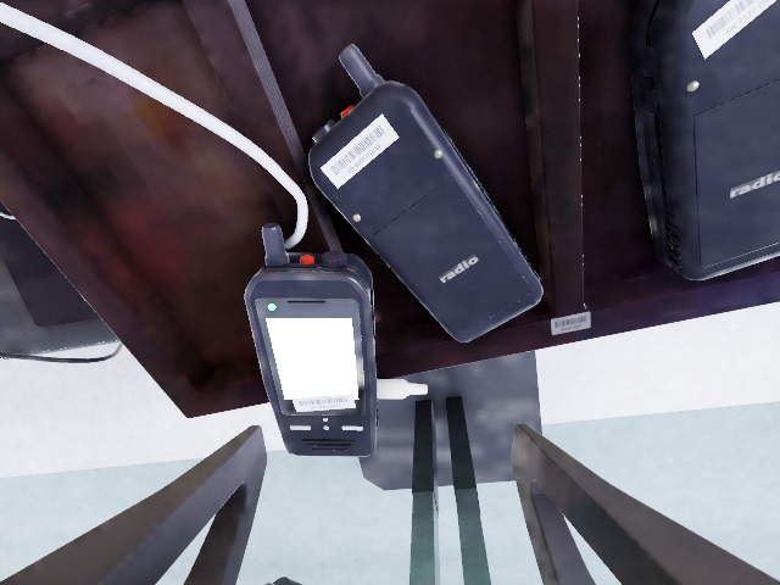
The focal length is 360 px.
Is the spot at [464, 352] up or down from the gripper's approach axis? In the gripper's own frame, pointing straight at the spot at [464, 352] requires the gripper to move down.
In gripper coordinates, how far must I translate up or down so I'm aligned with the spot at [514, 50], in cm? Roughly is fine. In the end effector's frame, the vertical correction needed to align with the spot at [514, 50] is 12 centimeters up.
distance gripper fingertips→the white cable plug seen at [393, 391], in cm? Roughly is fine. That's about 9 centimeters.
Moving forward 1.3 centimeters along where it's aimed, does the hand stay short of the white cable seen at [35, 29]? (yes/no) Yes
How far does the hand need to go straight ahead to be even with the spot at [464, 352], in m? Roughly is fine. About 0.09 meters along the axis.
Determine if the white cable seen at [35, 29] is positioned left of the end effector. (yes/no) Yes
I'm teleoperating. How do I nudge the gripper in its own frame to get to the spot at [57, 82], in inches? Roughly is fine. Measured from the fingertips in the end effector's frame, the spot at [57, 82] lies 6 inches to the left, 4 inches up and 4 inches forward.
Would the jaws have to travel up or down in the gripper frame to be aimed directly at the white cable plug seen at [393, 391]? In the tool frame, the vertical direction toward the white cable plug seen at [393, 391] is down.
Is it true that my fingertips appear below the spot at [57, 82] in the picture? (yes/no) Yes.
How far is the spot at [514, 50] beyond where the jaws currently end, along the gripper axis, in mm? Roughly 94 millimeters ahead of the tips.
